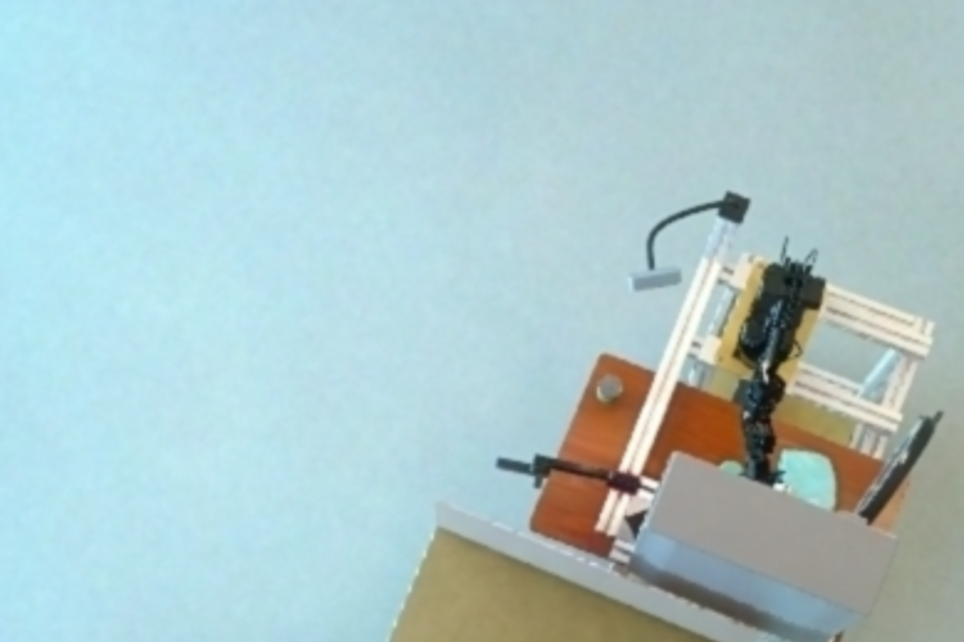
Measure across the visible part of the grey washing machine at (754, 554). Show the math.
True span: about 39.0 cm
Edges: (647, 512), (876, 602)
Apparent span = sqrt((876 - 647)^2 + (602 - 512)^2) = 246 px
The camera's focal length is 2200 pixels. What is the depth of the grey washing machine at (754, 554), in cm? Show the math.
Depth = focal length * true span / apparent span = 2200 * 39.0 / 246 = 348.8 cm
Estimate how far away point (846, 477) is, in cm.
407.6
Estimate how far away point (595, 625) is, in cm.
423.4
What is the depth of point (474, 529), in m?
4.146
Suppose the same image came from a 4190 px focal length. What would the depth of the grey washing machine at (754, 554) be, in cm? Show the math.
Depth = focal length * true span / apparent span = 4190 * 39.0 / 246 = 664.3 cm
